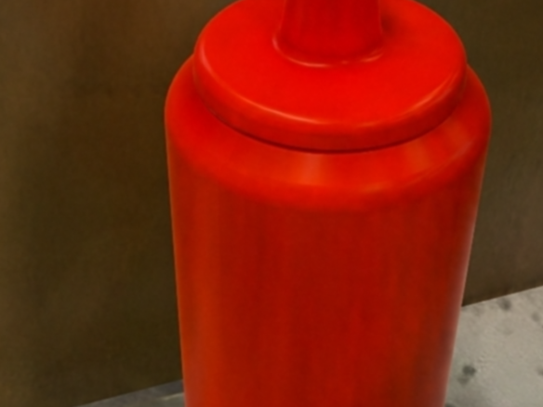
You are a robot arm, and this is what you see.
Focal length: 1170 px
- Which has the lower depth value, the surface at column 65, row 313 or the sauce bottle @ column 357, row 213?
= sauce bottle @ column 357, row 213
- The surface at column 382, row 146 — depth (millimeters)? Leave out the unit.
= 112
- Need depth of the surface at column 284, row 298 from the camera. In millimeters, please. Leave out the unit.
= 120
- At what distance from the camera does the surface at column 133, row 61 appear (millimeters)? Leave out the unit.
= 184
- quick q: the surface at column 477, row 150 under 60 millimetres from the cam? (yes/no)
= No.
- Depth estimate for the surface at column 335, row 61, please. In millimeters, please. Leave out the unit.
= 115
